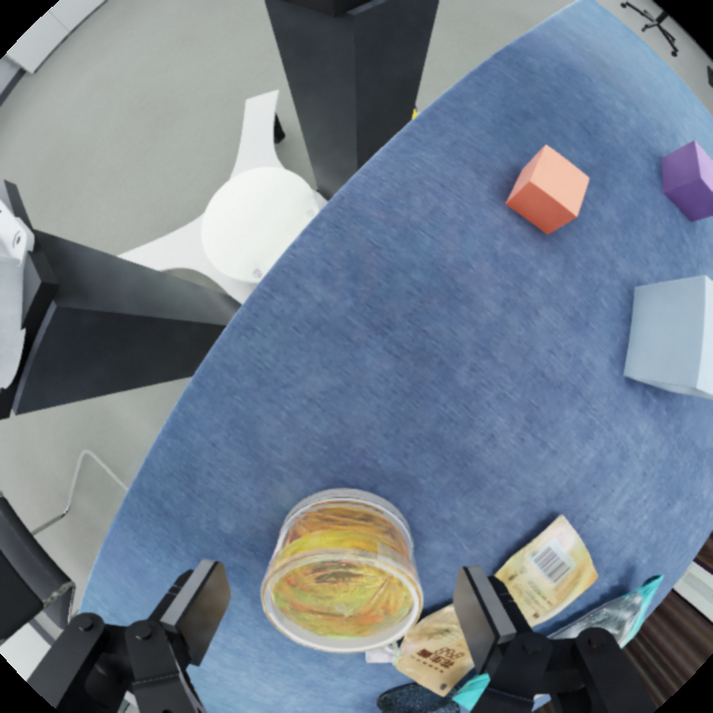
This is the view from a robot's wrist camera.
Operator: Which is at less depth: the orange pouch at pixel (560, 574) or the orange cube at pixel (547, 177)?
Robot: The orange cube
Operator: What distance separates the purple cube at pixel (673, 189) from the camera? Round it.
Robot: 15cm
Operator: If you stretched a string from the orange pouch at pixel (560, 574) straight to the purple cube at pixel (673, 189), how long would it be? Round it.
Robot: 34cm
Operator: Pick the farther one: the spot at (305, 66) or the spot at (468, 269).
Robot: The spot at (305, 66)
Operator: Could you estimate how far the spot at (406, 193) is from the camera? Round it.
Robot: 17cm
Operator: The spot at (593, 589) — depth? Round it.
Robot: 19cm
